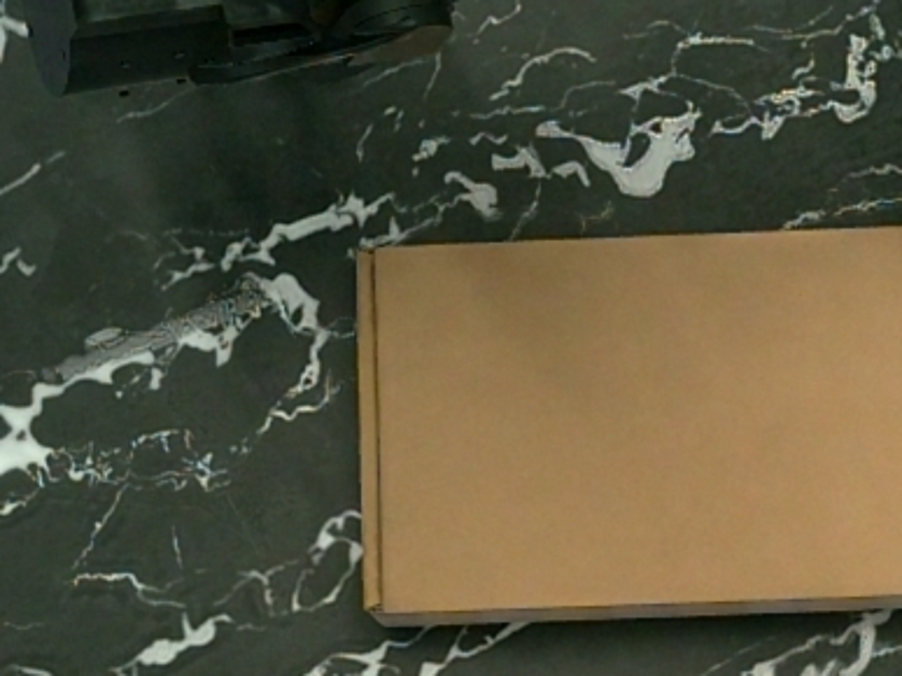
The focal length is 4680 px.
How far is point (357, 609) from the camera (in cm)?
169.7
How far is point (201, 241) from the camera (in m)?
1.714
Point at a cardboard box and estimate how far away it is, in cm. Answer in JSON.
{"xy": [665, 413], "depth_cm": 166.4}
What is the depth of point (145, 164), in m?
1.718
